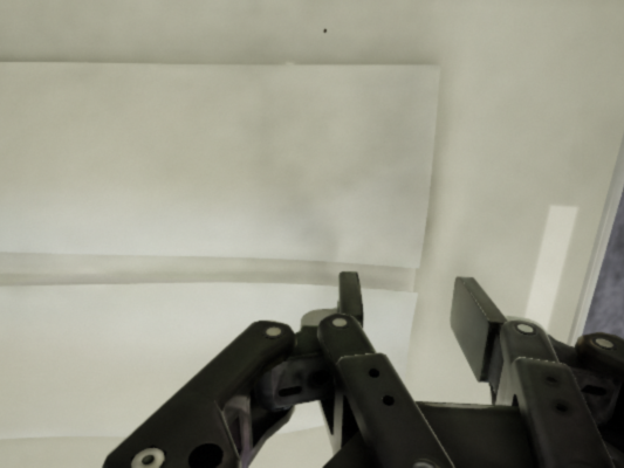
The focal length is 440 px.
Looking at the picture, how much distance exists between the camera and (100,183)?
173mm

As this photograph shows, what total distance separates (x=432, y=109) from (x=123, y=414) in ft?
0.646

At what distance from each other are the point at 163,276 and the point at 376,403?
0.132 meters

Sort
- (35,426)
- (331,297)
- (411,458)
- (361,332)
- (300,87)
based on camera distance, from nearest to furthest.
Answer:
(411,458) → (361,332) → (300,87) → (331,297) → (35,426)

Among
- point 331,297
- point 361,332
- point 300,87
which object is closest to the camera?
point 361,332

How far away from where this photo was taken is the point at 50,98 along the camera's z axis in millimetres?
167

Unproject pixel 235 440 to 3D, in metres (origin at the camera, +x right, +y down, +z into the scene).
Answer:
(-0.018, 0.048, 0.104)

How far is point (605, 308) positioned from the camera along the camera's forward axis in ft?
3.692

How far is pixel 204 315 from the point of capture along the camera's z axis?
0.638 ft

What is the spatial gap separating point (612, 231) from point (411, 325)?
1.105 meters

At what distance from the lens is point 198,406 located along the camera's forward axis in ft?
0.301

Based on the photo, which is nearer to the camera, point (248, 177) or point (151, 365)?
point (248, 177)

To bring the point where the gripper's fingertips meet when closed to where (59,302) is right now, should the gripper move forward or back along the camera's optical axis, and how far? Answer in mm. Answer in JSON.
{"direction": "forward", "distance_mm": 22}

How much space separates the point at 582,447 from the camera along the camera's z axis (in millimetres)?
76

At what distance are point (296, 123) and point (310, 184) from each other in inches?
0.92

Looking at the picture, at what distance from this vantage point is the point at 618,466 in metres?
0.083

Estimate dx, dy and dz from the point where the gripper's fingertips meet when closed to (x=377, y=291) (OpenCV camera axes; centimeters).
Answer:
(-0.8, 0.1, 1.4)

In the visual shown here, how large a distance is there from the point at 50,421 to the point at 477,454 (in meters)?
0.214

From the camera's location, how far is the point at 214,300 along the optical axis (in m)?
0.191

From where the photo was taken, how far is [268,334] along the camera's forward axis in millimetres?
118

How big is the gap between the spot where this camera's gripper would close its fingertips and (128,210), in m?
0.113

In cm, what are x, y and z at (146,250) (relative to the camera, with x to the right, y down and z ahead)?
(-6.8, 0.7, 18.4)

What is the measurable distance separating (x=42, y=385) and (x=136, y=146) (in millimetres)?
128

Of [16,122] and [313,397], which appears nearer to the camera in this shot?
[313,397]

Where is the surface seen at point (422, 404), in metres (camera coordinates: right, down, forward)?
(0.025, 0.038, 0.098)

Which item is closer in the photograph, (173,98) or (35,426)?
(173,98)

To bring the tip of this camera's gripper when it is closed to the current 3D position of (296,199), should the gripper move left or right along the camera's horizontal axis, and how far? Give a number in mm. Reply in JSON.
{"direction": "left", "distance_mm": 42}
